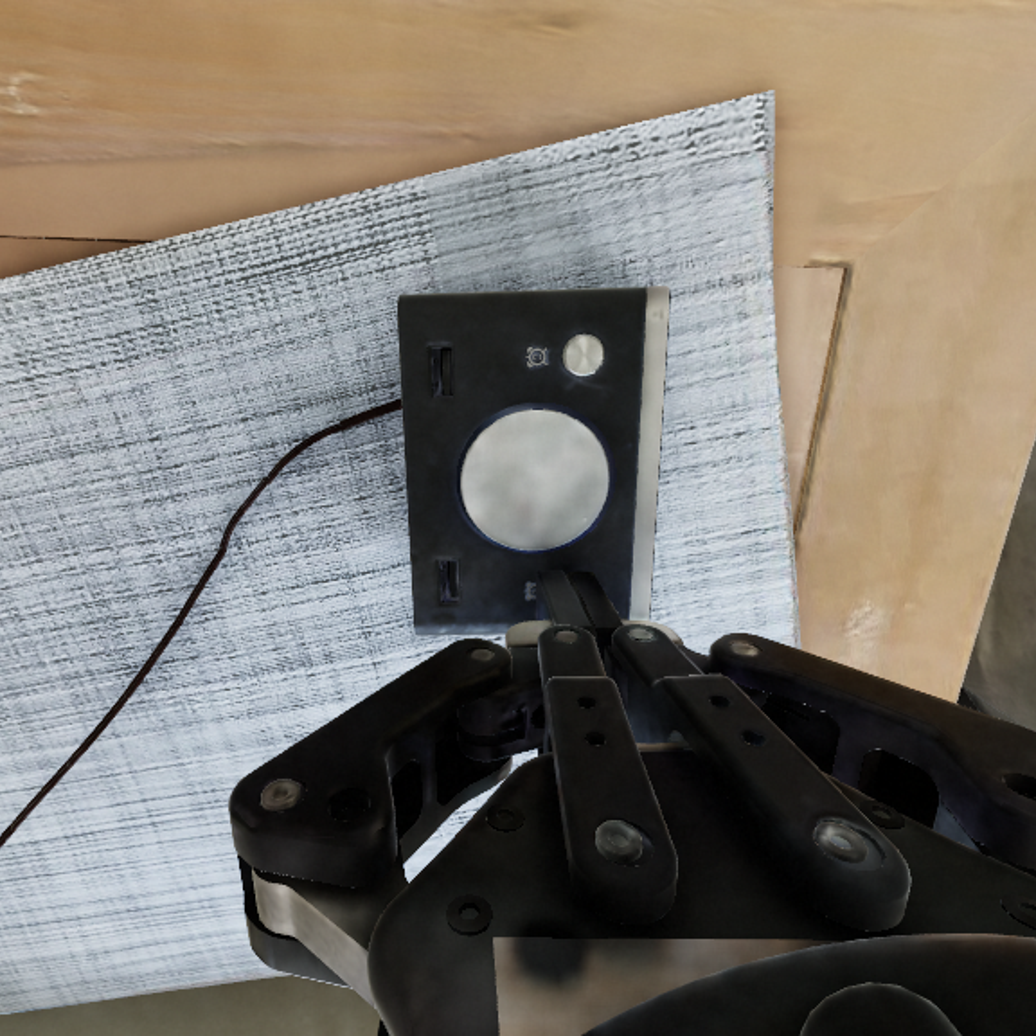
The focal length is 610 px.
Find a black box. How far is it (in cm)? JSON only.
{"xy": [509, 430], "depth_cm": 15.9}
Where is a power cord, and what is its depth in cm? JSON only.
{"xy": [45, 792], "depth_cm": 24.1}
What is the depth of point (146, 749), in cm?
27.0
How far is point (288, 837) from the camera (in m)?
0.078
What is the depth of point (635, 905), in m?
0.064
